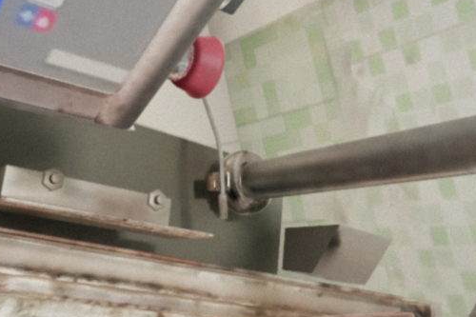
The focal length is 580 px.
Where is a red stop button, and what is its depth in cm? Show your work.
Location: (208, 75)
Edge pixels: (187, 94), (219, 39)
Apparent size = sqrt((219 - 187)^2 + (94 - 39)^2) = 64 px
Physical size ≈ 3.6 cm
Depth = focal length * physical size / apparent size = 580 * 3.6 / 64 = 32.6 cm
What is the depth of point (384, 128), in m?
1.53
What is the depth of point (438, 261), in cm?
144.9
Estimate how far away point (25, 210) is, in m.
0.44
